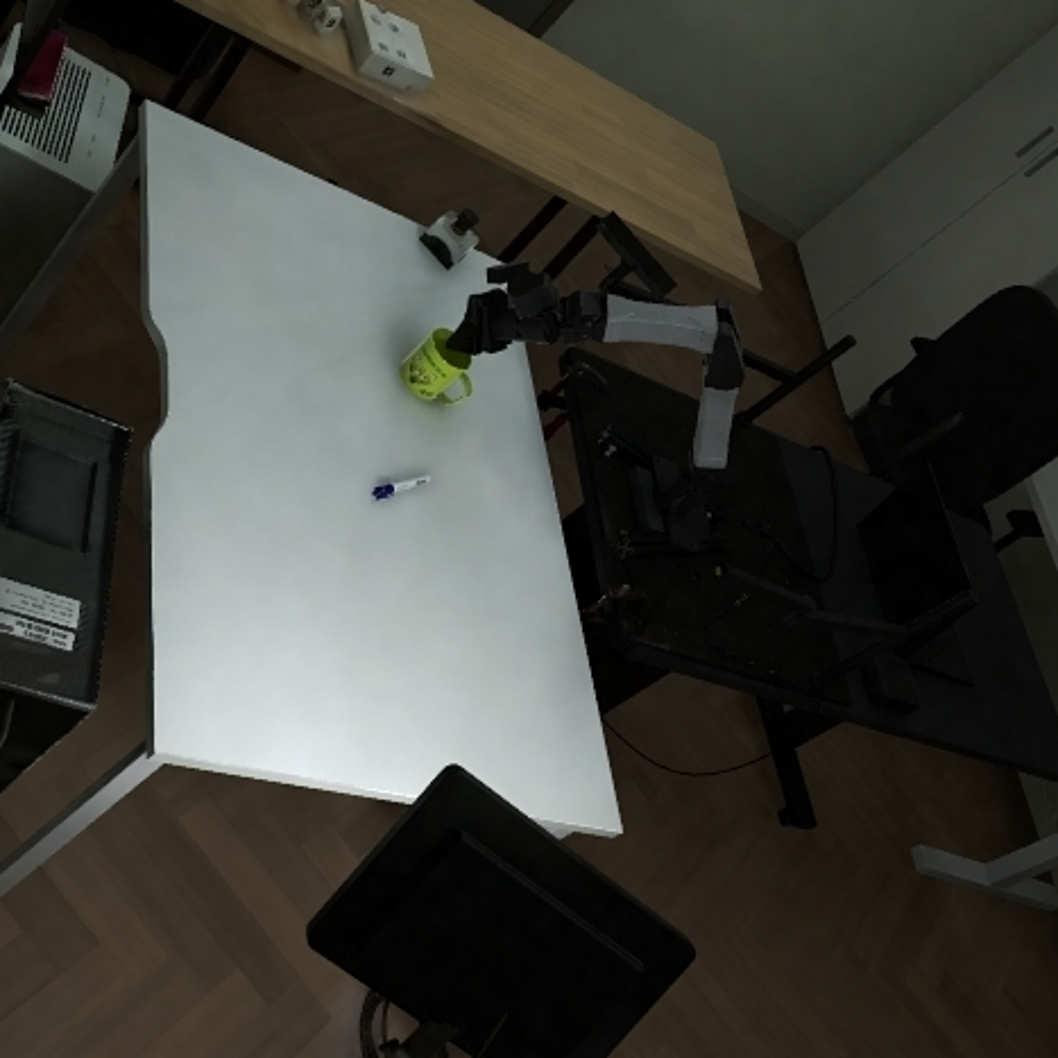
Q1. Can you estimate how wide the white box near x=379, y=55 actually is?
A1. About 20 cm.

Q2. What's the distance from my viewpoint to the white box near x=379, y=55?
A2. About 297 cm.

Q3. Measure the white box near x=379, y=55 to the green mug near x=442, y=370, straight line.
A3. About 90 cm.

